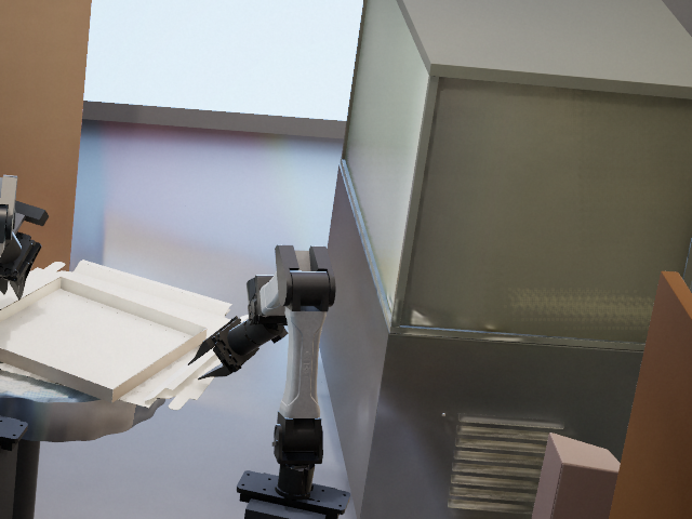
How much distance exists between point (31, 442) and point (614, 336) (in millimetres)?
1458

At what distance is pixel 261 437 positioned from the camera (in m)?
5.641

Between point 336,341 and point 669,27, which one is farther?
point 336,341

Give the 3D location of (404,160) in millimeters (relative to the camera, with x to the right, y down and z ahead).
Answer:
(138, -232, 4975)

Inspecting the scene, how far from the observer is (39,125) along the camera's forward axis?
5.588m

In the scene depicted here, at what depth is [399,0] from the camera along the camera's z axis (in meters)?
5.141

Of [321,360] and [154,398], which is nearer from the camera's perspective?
[154,398]

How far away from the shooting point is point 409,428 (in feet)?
16.598

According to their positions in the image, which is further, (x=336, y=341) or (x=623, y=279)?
(x=336, y=341)

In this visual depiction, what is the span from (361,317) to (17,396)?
57.43 inches

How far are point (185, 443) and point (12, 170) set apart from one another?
860 mm

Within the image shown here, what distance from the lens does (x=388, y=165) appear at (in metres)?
5.188

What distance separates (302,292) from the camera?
372.6 cm

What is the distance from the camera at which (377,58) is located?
5467mm

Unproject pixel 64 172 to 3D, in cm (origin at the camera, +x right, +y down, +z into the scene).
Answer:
(-75.1, -23.2, 565.4)

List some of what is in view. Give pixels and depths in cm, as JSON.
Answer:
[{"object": "white tray", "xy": [51, 332], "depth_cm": 427.4}]

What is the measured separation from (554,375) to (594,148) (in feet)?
1.892

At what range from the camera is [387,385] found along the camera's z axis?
5.004m
